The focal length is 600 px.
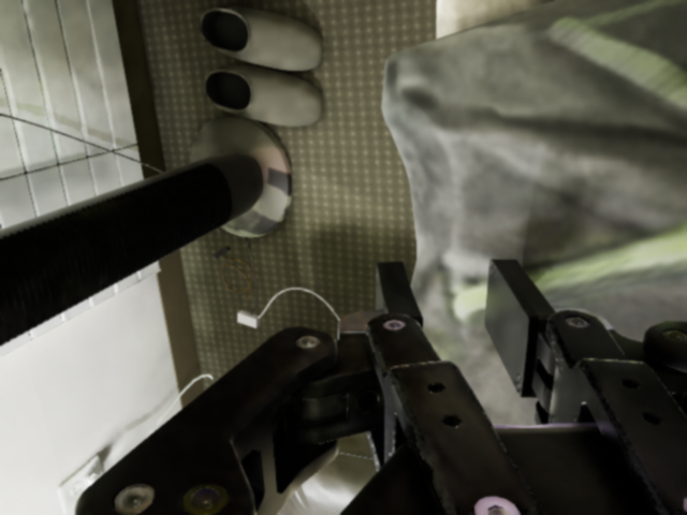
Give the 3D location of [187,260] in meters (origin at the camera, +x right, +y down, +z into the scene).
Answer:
(-0.416, 0.007, 1.598)

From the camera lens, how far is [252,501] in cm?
8.0

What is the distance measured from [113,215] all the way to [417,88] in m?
0.865

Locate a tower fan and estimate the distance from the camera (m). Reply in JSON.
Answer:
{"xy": [205, 191], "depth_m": 1.158}

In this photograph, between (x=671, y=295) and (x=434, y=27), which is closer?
(x=671, y=295)

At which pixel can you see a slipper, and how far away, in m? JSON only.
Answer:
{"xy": [228, 26], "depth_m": 1.306}

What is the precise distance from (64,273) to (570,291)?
0.817m

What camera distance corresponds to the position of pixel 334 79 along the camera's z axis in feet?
4.164

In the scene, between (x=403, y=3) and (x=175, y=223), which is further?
(x=403, y=3)

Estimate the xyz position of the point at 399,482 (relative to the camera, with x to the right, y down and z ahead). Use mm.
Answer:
(8, 32, 85)

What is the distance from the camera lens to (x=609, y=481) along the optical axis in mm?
85

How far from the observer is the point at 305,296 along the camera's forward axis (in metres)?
1.489

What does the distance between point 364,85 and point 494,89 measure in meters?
1.132

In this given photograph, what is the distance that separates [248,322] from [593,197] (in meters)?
1.457

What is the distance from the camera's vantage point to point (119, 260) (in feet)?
3.104

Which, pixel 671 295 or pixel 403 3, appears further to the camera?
pixel 403 3

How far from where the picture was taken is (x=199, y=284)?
161.1 cm

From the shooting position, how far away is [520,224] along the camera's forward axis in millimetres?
166

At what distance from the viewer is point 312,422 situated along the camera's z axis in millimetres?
121
